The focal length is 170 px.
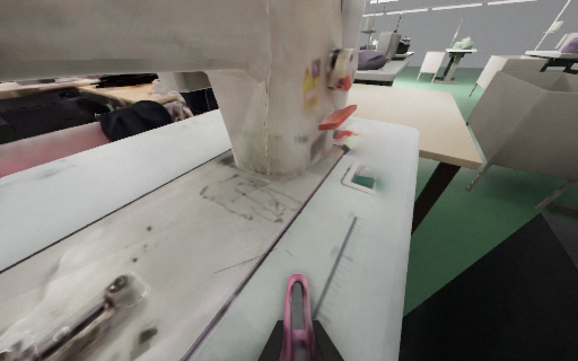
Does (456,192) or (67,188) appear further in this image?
(456,192)

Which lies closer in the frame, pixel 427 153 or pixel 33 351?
pixel 33 351

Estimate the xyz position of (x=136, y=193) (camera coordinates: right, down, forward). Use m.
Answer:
(-0.196, 0.017, 0.224)

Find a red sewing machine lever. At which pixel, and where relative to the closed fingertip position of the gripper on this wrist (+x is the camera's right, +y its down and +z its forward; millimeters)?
(338, 122), offset (50, -157, 81)

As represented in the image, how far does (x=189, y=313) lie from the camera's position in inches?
4.86

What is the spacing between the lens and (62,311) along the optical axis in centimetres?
12.4

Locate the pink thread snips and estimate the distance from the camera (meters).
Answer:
(292, 346), 0.104 meters

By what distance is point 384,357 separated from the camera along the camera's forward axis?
106 millimetres

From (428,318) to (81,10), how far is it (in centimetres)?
53.9

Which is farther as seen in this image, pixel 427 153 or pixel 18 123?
pixel 18 123

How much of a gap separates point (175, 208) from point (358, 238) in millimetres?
204

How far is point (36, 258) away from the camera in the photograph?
0.510 feet

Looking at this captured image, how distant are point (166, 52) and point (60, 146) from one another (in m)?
0.810

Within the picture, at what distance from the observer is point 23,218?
0.633ft

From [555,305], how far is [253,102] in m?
0.330

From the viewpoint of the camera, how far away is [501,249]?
23.0cm

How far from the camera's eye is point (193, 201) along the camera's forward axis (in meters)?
0.211

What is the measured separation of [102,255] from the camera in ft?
0.517

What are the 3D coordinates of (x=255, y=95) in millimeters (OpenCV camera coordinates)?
(-32, -83, 169)
